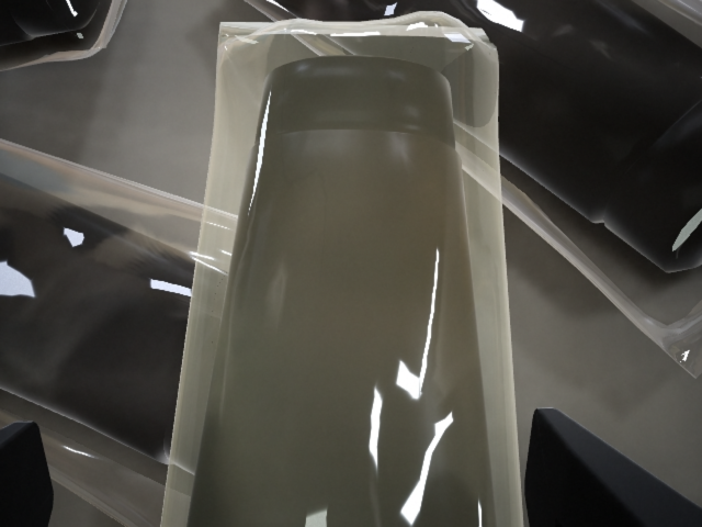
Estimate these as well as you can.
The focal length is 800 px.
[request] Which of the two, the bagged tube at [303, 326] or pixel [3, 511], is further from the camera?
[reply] bagged tube at [303, 326]
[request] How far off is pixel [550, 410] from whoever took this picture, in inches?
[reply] 4
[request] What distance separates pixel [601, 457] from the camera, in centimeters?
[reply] 8
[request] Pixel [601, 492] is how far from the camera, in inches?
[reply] 3
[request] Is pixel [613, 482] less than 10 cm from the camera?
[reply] yes
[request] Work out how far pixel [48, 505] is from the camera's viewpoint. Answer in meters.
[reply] 0.11
